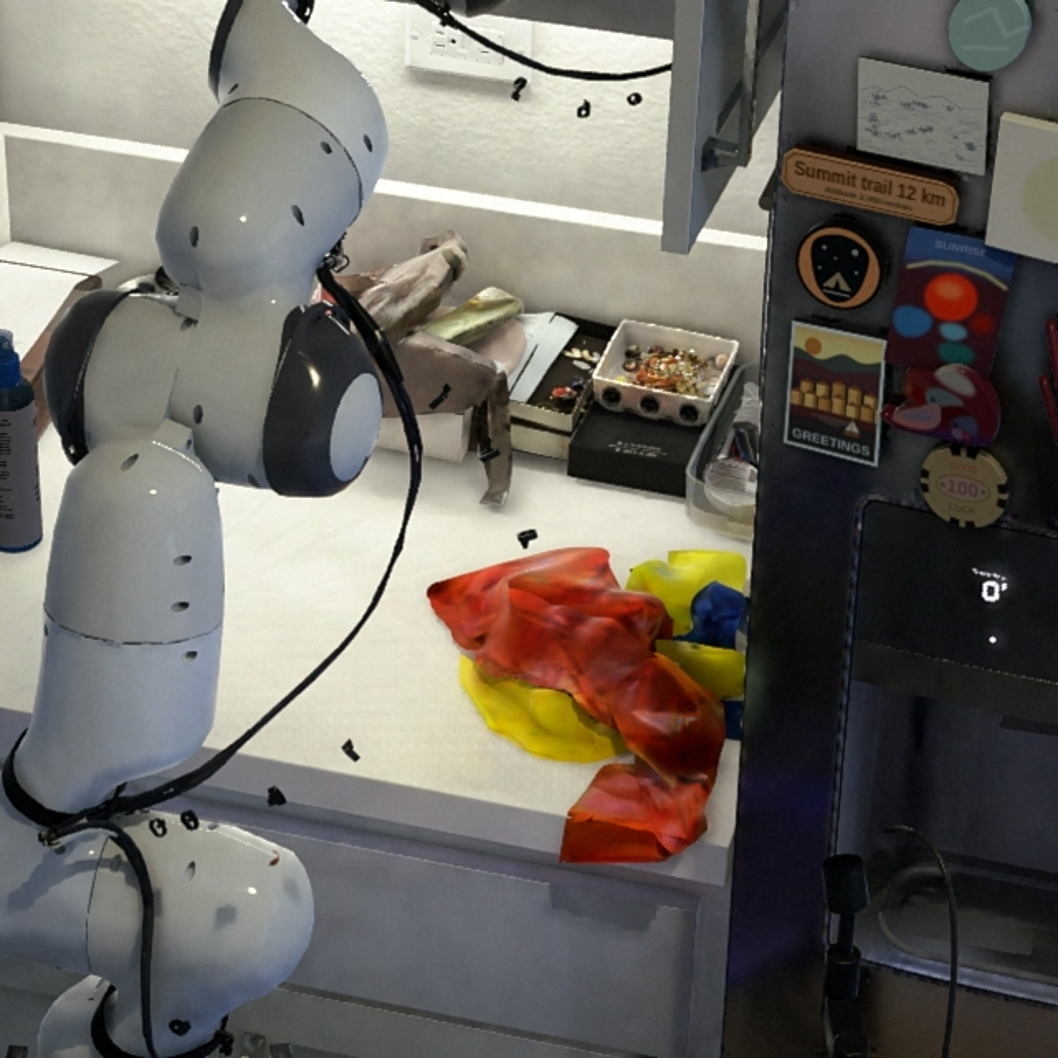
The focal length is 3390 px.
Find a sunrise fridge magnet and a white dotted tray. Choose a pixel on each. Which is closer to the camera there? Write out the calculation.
Sunrise fridge magnet: pixel (967, 308), depth ≈ 210.9 cm
White dotted tray: pixel (642, 333), depth ≈ 303.3 cm
Compare the depths: 210.9 < 303.3
Answer: sunrise fridge magnet
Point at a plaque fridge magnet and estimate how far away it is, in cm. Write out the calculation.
Pixel: (809, 167)
Opposite edges: (783, 165), (960, 205)
Apparent span = √((960 − 783)² + (205 − 165)²) = 181 px
Physical span ≈ 11.3 cm
Depth = focal length × physical span ÷ apparent span = 3390 × 11.3 ÷ 181 = 211.6 cm
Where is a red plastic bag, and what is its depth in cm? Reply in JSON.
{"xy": [652, 703], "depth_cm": 259.6}
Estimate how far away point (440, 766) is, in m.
2.599
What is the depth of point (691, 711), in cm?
260.7
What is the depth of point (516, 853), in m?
2.634
